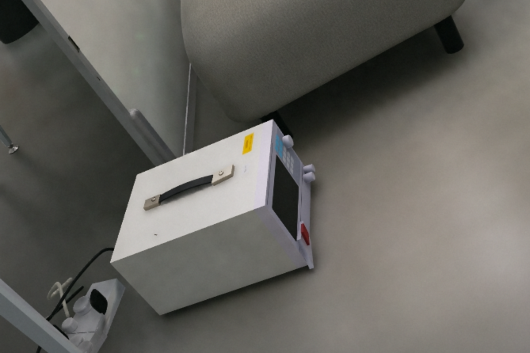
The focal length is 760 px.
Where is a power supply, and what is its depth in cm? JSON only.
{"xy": [258, 205], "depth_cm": 127.3}
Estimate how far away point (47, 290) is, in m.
1.717
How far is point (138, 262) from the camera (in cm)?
135.5
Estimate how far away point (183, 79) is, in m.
2.054
